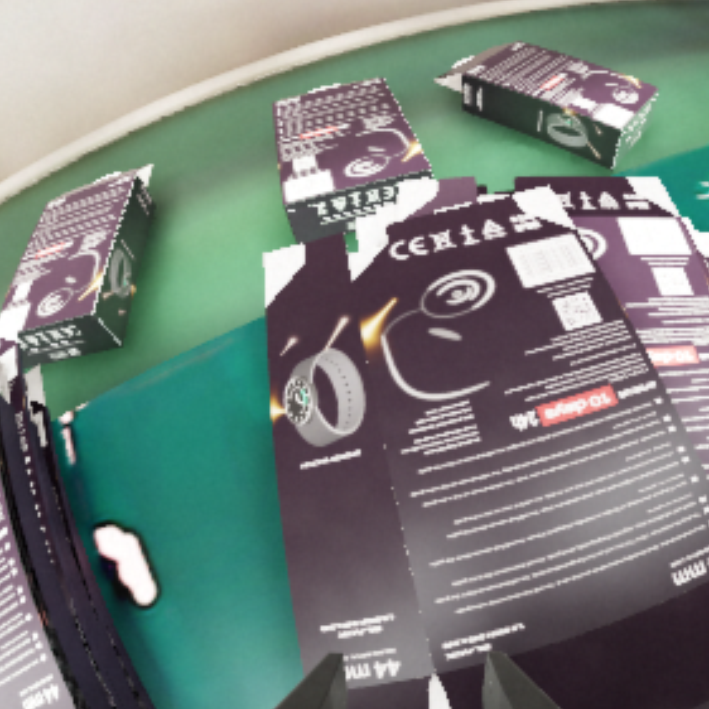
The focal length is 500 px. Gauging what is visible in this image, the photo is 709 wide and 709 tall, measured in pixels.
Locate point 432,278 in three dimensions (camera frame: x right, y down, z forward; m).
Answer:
(0.031, -0.031, 0.199)

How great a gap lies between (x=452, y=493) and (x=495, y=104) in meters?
0.356

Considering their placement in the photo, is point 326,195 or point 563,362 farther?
point 326,195

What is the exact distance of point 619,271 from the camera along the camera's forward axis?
0.620 ft

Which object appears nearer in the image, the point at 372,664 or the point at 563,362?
the point at 372,664

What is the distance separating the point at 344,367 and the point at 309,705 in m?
0.131

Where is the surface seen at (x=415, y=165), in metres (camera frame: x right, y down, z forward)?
(0.039, -0.126, 0.316)

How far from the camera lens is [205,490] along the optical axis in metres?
0.211

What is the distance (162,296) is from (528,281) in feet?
0.861

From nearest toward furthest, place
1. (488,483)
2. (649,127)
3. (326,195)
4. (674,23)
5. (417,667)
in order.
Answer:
(417,667), (488,483), (326,195), (649,127), (674,23)

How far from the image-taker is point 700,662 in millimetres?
104

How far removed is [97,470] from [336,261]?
0.156 metres

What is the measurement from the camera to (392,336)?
18.8 centimetres

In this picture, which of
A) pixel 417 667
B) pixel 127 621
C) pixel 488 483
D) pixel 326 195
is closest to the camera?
pixel 417 667

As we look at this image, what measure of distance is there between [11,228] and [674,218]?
59.5 cm

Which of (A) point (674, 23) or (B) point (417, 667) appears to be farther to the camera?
(A) point (674, 23)

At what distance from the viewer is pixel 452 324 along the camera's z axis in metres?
0.185

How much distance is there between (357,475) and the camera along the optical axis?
162 mm

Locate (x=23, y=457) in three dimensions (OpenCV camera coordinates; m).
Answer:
(-0.157, 0.050, 0.201)

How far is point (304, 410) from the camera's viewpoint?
0.593ft

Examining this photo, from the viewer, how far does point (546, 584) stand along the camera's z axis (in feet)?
0.424

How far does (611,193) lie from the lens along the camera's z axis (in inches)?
8.45

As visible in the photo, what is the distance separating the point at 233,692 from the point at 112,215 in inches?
12.99
